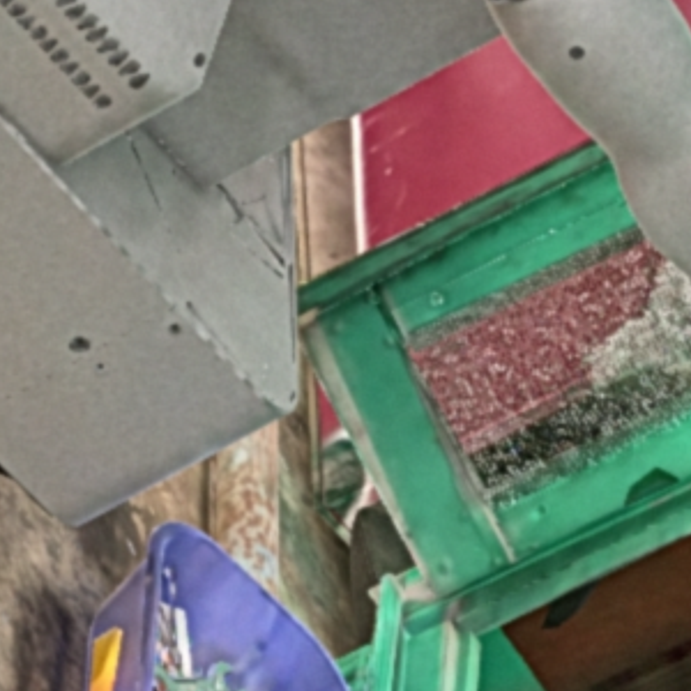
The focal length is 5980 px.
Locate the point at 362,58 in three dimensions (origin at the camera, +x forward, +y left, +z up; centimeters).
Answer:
(422.5, -1.2, 20.2)

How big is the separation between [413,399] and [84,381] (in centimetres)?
41.7

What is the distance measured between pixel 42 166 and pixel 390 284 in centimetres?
52.8

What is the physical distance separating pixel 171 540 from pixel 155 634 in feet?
0.455

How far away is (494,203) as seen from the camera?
4.491 meters

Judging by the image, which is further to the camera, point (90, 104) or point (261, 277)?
point (261, 277)

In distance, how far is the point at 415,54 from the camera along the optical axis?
166.29 inches

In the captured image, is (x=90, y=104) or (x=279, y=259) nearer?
(x=90, y=104)

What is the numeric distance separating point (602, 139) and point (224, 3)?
0.285m

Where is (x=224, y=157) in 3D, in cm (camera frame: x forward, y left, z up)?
(429.4, 8.7, 13.5)

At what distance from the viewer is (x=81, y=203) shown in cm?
410.5

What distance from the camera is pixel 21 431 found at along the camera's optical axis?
13.901 feet

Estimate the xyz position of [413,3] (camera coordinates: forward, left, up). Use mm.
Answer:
(4194, -48, 240)

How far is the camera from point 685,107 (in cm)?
398.5

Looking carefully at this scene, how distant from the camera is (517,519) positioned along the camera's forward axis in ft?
14.930

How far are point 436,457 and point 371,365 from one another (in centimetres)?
8.6

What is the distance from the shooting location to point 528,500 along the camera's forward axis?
4.546m

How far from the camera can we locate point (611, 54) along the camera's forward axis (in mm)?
3945

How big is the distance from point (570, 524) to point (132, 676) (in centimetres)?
42.2

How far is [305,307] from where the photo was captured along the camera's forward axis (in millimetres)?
4556
